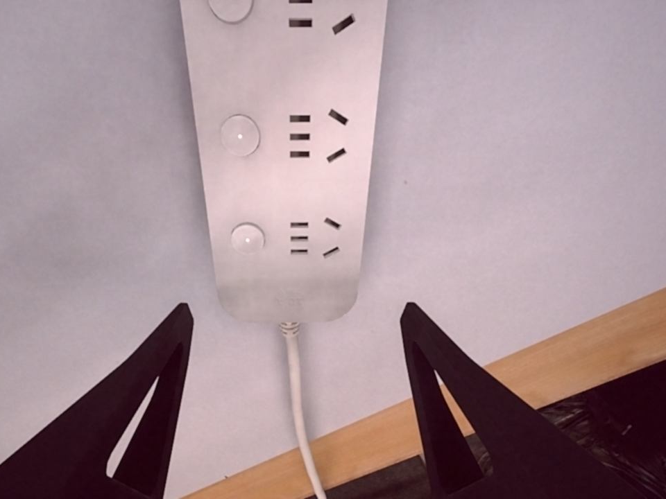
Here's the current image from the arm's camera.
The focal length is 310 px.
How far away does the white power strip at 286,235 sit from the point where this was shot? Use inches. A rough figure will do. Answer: 5 in
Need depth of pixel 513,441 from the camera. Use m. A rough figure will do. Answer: 0.08 m
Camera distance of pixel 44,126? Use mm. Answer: 125 mm
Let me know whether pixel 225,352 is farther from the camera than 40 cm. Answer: Nope
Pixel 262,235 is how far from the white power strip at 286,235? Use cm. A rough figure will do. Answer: 1 cm
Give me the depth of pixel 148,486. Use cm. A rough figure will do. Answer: 9 cm
